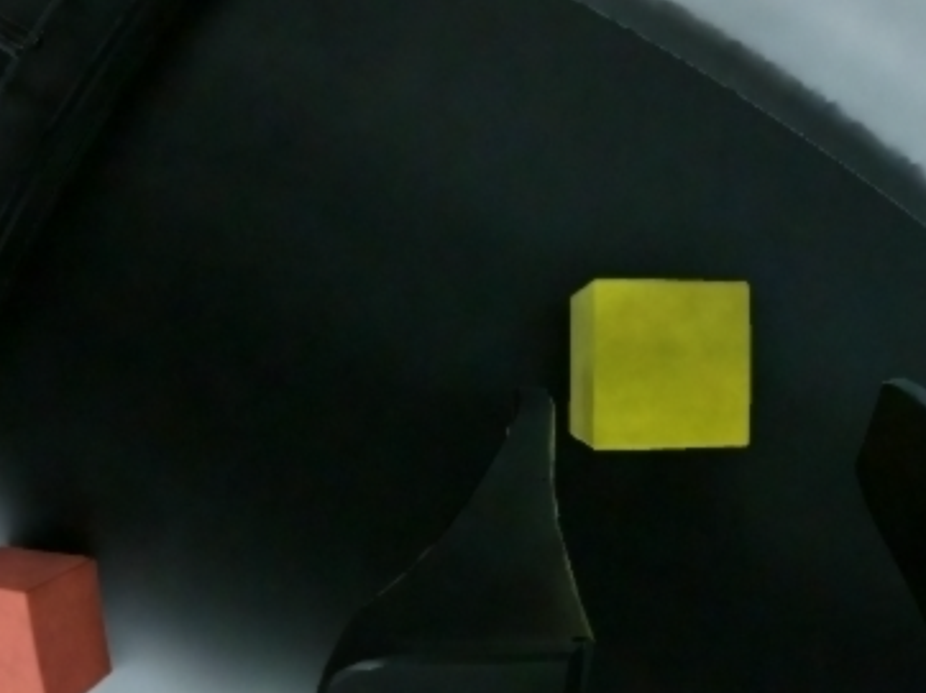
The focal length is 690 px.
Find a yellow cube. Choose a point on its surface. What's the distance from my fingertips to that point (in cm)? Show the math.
Where the fingertips would meet: pixel (712, 426), depth ≈ 12.3 cm
Yellow cube: pixel (633, 354), depth ≈ 13.8 cm
Ahead = object depth - fingertip depth = 13.8 - 12.3 = 1.5 cm
Right of the fingertips ≈ -1.3 cm
Down from the fingertips ≈ -1.3 cm
Straight-line distance = √(ahead² + right² + down²) = √(1.5² + (-1.3)² + (-1.3)²) = 2.4 cm
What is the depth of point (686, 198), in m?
0.18
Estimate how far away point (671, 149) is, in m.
0.18
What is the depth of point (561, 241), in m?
0.17
